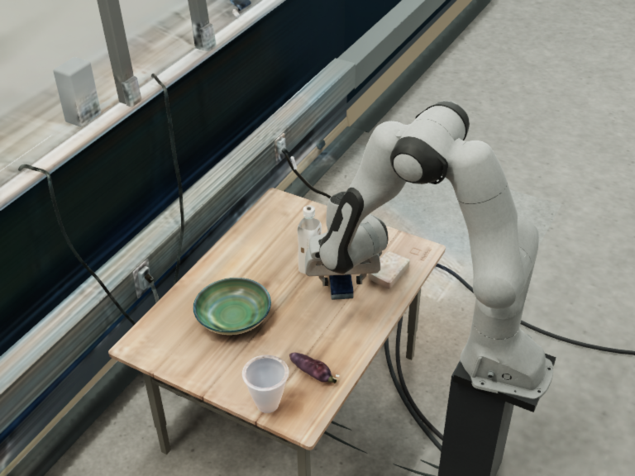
Estimate depth: the green bowl located at 231,306. Answer in a sentence. The depth of the green bowl located at 231,306 is 2.26 m.
Depth of the point at 192,344 from the viewer? Answer in a sentence. The estimated depth of the point at 192,344 from the camera is 2.17 m.
distance camera the off-white sponge located at 393,273
Answer in a sentence. The distance between the lens and the off-white sponge located at 393,273 is 2.32 m.
I wonder if the point at 299,323 is further away from the camera than the point at 462,174. yep
